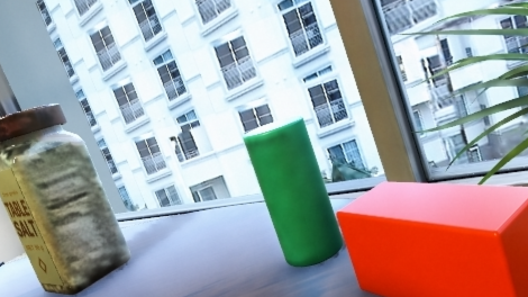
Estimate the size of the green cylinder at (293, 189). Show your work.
Physical size ≈ 6.5 cm
Edge pixels: (271, 122), (317, 262)
Size in pixels = √((317 − 271)² + (262 − 122)²) = 147 px
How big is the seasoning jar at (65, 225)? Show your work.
Physical size ≈ 9.5 cm
Edge pixels: (27, 133), (90, 285)
Size in pixels = √((90 − 27)² + (285 − 133)²) = 165 px
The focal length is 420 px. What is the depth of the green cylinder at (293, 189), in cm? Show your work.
Distance from the camera = focal length × physical size / size in pixels = 420 × 6.5 / 147 = 18.6 cm
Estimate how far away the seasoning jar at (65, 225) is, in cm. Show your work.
Distance from the camera = focal length × physical size / size in pixels = 420 × 9.5 / 165 = 24.2 cm
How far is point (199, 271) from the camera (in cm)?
22.0
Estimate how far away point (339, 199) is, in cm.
25.7
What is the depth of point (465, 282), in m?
0.114
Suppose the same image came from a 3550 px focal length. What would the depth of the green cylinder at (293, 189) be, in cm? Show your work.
Distance from the camera = focal length × physical size / size in pixels = 3550 × 6.5 / 147 = 157.0 cm
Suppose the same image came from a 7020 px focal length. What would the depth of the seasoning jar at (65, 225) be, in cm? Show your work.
Distance from the camera = focal length × physical size / size in pixels = 7020 × 9.5 / 165 = 404.2 cm
